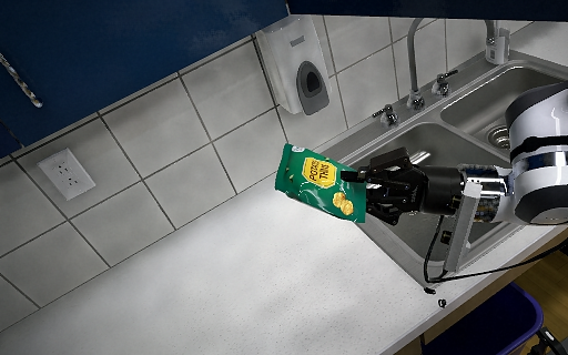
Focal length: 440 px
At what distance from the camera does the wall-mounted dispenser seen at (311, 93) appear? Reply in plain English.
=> Roughly 1106 mm from the viewpoint.
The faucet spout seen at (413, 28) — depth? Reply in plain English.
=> The depth is 1175 mm.
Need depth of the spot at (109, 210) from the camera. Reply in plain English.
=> The camera is 1122 mm from the spot at (109, 210).
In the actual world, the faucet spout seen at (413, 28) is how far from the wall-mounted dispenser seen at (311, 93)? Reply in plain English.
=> Around 343 mm.
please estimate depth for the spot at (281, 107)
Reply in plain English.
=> Somewhere near 1218 mm.
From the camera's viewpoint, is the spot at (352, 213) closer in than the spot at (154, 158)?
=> Yes
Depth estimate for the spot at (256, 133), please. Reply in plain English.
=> Around 1222 mm.
